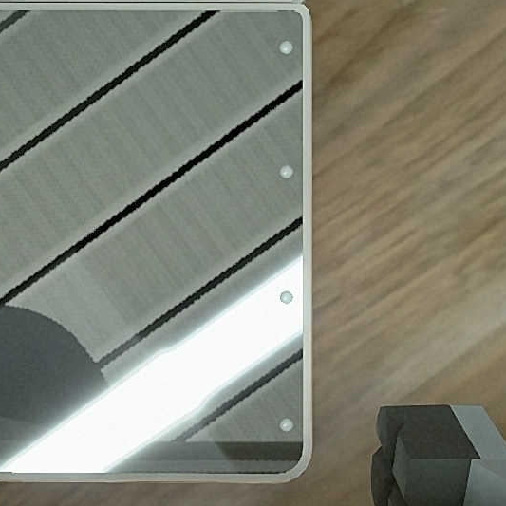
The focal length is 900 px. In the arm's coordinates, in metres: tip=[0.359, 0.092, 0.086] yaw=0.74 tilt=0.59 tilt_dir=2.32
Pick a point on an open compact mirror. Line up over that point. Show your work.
Open compact mirror: at (190, 165)
Spot straight below the gripper: (134, 439)
Error right in the image ≈ 0.010 m
Error up in the image ≈ 0.046 m
Image right, in the arm's axes = (cos(yaw), sin(yaw)) = (cos(0.74), sin(0.74)) = (0.738, 0.674)
Image up, in the arm's axes = (-sin(yaw), cos(yaw)) = (-0.674, 0.738)
Move = error right · image right + error up · image up = 0.010 · (0.738, 0.674) + 0.046 · (-0.674, 0.738) = (-0.024, 0.041) m
Goal = tip + move = (0.359, 0.092) + (-0.024, 0.041) = (0.335, 0.133) m
Distance to move = √((-0.024)² + 0.041²) = 0.048 m
Lined up already (within 0.02 m)? 0.048 ≥ 0.02, so no
